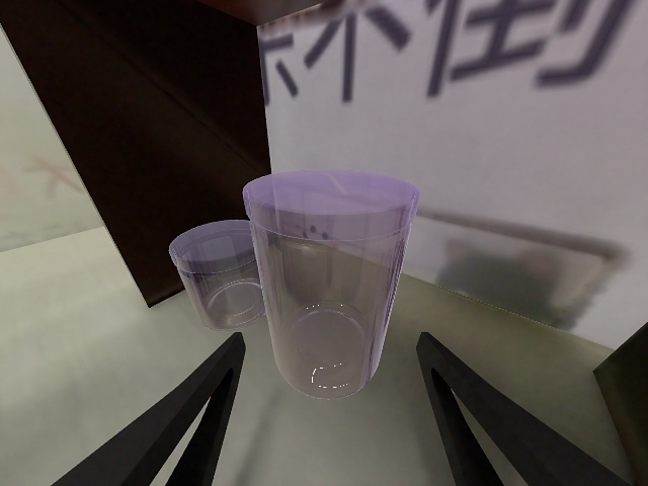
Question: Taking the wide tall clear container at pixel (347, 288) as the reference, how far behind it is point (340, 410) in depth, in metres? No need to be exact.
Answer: From the viewpoint, point (340, 410) is farther than the wide tall clear container at pixel (347, 288) by approximately 0.05 metres.

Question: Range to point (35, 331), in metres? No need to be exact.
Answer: Point (35, 331) lies at roughly 0.20 metres from the camera.

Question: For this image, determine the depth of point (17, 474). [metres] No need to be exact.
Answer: The camera sees point (17, 474) at a depth of 0.12 metres.

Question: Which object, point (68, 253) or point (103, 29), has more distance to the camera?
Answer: Of point (68, 253) and point (103, 29), the one sitting further away is point (68, 253).

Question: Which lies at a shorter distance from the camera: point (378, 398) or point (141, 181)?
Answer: Between point (378, 398) and point (141, 181), the lens is nearest to point (378, 398).

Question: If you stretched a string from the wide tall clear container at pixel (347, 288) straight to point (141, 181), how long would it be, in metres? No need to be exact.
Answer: The distance of the wide tall clear container at pixel (347, 288) from point (141, 181) is about 0.21 metres.

